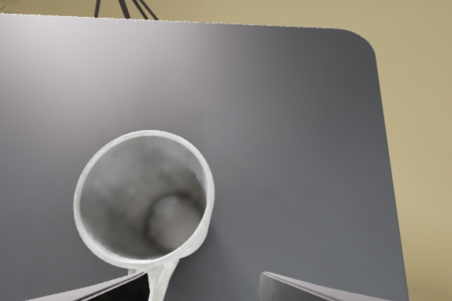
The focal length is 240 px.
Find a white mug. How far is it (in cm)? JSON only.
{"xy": [130, 189], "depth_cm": 20.5}
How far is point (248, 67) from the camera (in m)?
0.328
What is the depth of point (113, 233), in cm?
17.3
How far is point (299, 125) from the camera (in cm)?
29.2
